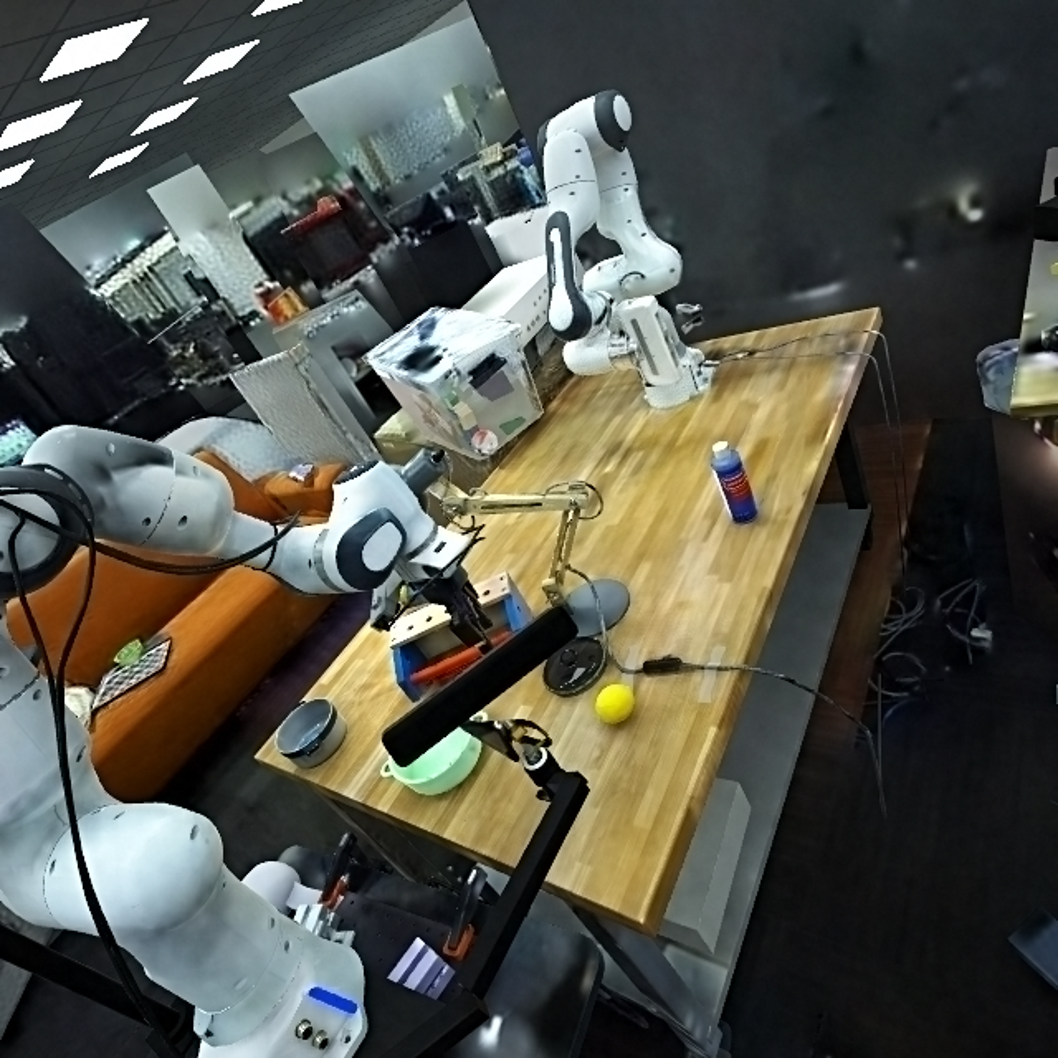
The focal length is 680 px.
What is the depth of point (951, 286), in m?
2.11
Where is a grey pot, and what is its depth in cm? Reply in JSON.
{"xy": [309, 757], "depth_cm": 125.2}
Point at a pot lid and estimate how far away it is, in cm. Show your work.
Location: (574, 658)
Endpoints: (548, 689), (605, 645)
Size in the image = sqrt((605 - 548)^2 + (689 - 645)^2) = 72 px
Actual size ≈ 11.9 cm
Distance = focal length * actual size / size in the image = 680 * 11.9 / 72 = 112.4 cm
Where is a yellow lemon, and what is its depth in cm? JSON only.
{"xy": [610, 701], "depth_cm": 100.8}
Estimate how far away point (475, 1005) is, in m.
0.43
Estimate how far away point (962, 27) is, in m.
1.70
